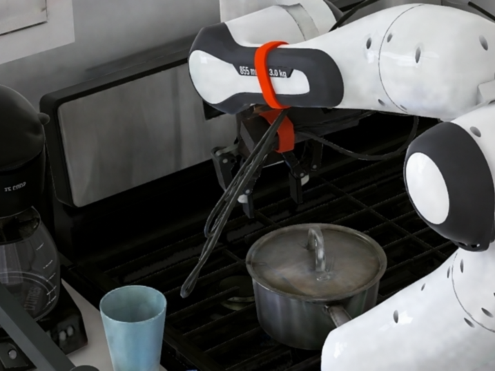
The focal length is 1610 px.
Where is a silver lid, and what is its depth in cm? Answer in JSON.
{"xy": [297, 270], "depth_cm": 220.3}
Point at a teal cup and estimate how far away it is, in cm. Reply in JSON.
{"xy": [129, 333], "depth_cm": 211.5}
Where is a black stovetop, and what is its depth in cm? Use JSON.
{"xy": [340, 181], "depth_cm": 262.5}
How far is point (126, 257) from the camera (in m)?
2.48
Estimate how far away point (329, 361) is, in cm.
169.1
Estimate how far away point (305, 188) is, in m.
2.67
